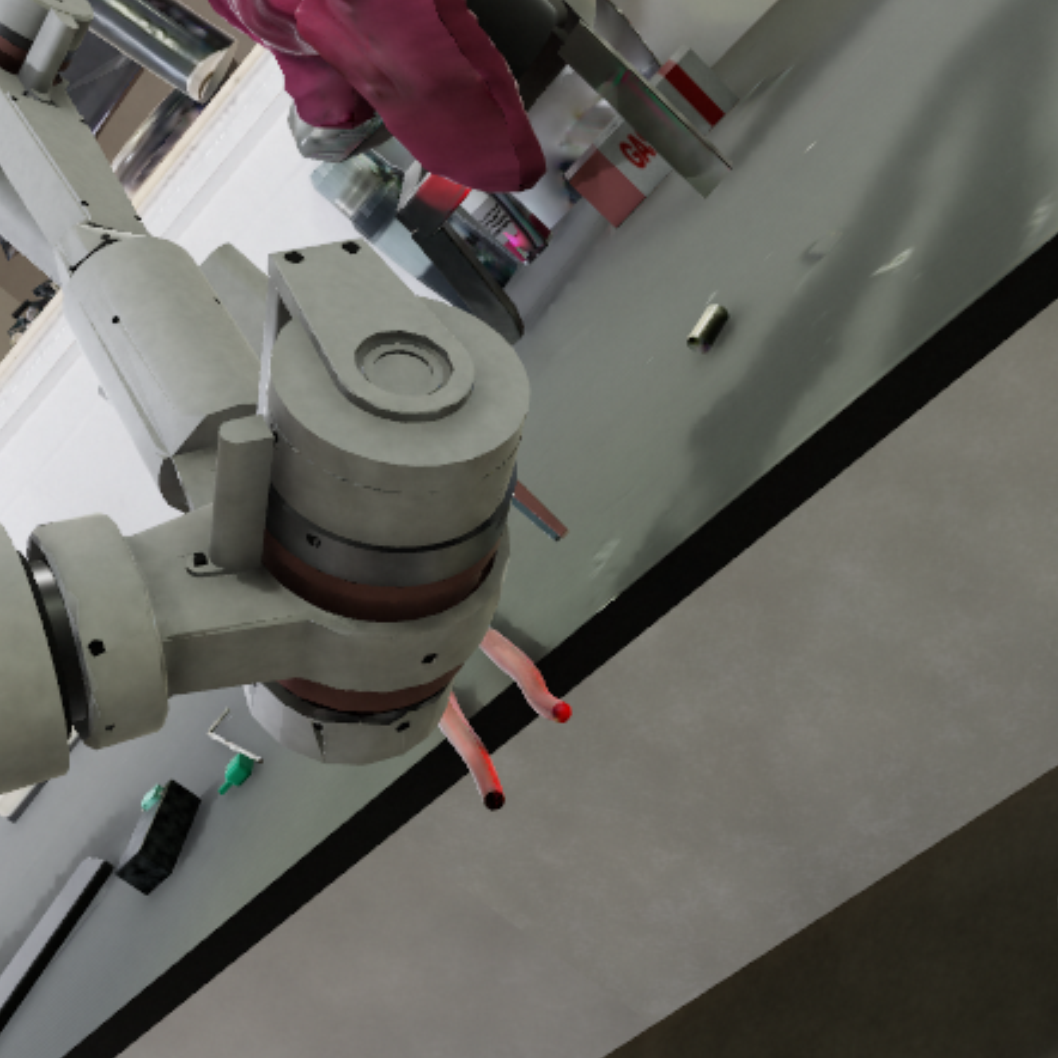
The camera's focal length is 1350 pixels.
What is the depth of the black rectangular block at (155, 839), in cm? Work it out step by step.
Physical span ≈ 7.8 cm
Opposite edges: (136, 888), (179, 783)
Span in the image = √((179 - 136)² + (888 - 783)²) = 113 px
Depth = focal length · physical span / span in the image = 1350 · 7.8 / 113 = 93.2 cm
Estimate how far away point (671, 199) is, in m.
1.07
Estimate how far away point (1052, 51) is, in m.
0.66
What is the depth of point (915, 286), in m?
0.60
